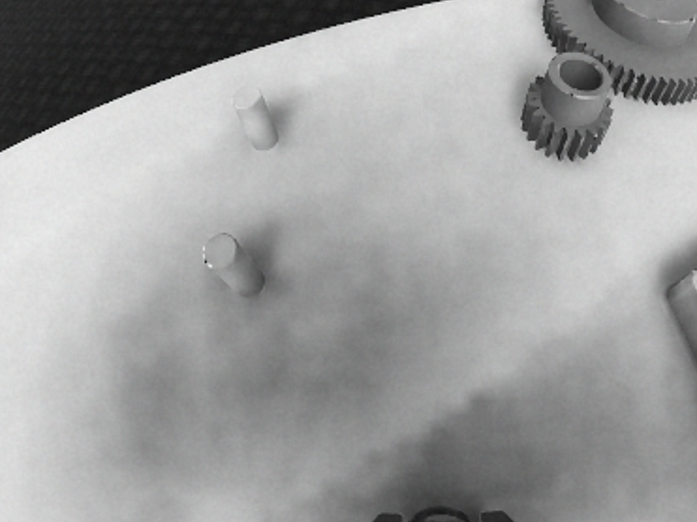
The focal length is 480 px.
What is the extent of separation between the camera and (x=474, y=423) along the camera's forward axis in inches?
3.53

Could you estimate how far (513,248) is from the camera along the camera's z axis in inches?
4.02

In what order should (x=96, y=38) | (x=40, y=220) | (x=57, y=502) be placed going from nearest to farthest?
(x=57, y=502)
(x=40, y=220)
(x=96, y=38)

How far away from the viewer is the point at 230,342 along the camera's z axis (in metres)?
0.10

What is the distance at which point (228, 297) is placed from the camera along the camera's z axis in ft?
0.35

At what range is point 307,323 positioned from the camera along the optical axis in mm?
103

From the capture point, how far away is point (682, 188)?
10.0 centimetres

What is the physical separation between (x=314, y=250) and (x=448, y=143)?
0.04 m

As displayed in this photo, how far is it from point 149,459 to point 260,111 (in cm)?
8.4

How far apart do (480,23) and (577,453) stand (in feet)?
0.40

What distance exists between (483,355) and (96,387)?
0.296ft

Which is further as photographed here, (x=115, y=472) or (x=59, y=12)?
(x=59, y=12)

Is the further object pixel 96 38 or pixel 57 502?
pixel 96 38

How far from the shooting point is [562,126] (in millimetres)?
100

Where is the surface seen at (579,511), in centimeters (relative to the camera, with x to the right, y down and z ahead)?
(4.3, 5.2, 7.9)

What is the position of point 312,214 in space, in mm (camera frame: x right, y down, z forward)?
(-8, -11, 113)

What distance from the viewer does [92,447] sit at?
0.323ft
